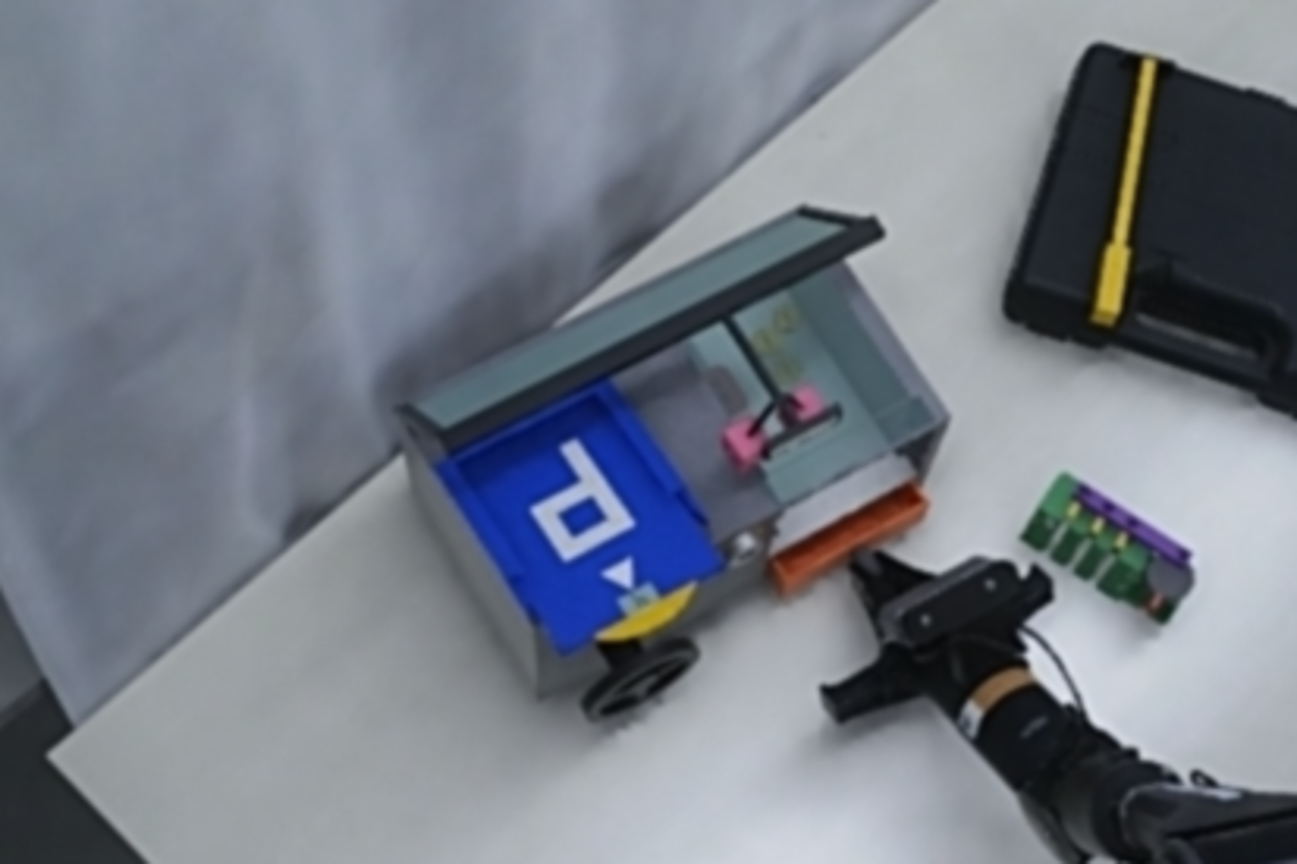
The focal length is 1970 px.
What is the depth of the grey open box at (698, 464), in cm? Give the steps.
True size ≈ 30.4 cm
Edge pixels: (467, 580), (912, 358)
Size in pixels = √((912 − 467)² + (580 − 358)²) = 497 px
Distance = focal length × true size / size in pixels = 1970 × 30.4 / 497 = 120.5 cm
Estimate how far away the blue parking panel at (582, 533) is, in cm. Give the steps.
True size ≈ 9.4 cm
Edge pixels: (521, 565), (665, 492)
Size in pixels = √((665 − 521)² + (565 − 492)²) = 161 px
Distance = focal length × true size / size in pixels = 1970 × 9.4 / 161 = 115.0 cm
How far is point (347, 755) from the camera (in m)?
1.22
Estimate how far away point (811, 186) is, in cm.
139.1
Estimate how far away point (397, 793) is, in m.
1.22
